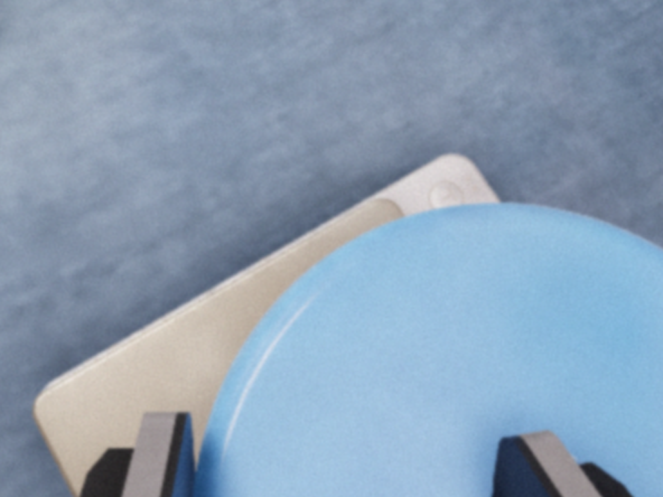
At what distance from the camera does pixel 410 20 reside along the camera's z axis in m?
0.233

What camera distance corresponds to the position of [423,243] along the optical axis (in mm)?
138

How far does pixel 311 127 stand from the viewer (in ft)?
0.728

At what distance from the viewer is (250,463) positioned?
126 mm

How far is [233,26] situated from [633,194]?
122mm

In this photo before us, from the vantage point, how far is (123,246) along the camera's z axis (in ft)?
0.684

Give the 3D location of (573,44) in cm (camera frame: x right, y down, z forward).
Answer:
(7.1, -6.0, 23.6)

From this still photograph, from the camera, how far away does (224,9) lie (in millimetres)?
228

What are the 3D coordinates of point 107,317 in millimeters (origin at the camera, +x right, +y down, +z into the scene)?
(-57, 17, 204)

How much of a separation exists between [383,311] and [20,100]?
0.441 ft

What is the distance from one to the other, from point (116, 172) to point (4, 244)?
1.35 inches

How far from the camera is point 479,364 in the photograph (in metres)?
0.132

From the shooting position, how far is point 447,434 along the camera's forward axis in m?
0.129

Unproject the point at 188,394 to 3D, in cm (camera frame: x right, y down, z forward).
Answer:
(-3.3, 3.3, 18.3)

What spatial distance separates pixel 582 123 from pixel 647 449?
12.1 centimetres

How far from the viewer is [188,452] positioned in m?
0.123
